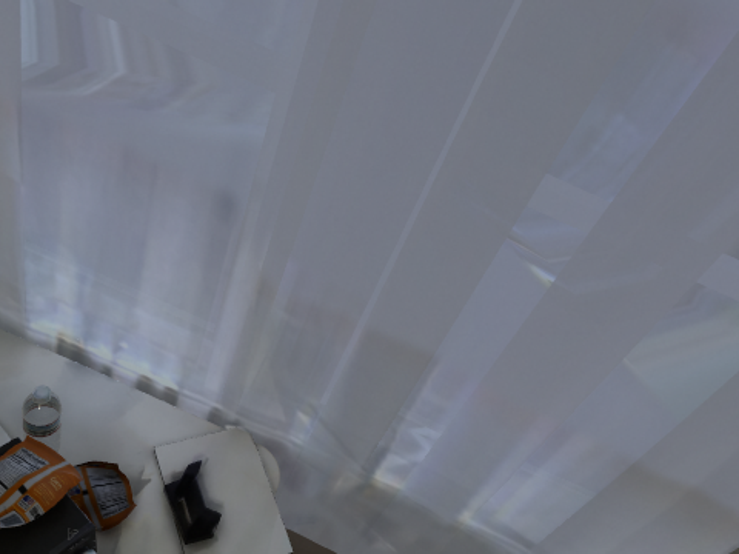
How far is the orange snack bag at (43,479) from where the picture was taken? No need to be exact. 99 cm.
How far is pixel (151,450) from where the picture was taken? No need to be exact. 133 cm.
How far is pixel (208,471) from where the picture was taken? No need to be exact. 134 cm.
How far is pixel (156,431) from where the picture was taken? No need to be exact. 137 cm.
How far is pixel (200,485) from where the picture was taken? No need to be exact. 131 cm.
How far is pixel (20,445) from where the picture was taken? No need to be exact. 105 cm.
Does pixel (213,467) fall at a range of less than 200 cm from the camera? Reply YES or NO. YES.
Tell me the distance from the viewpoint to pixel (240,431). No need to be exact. 142 cm.
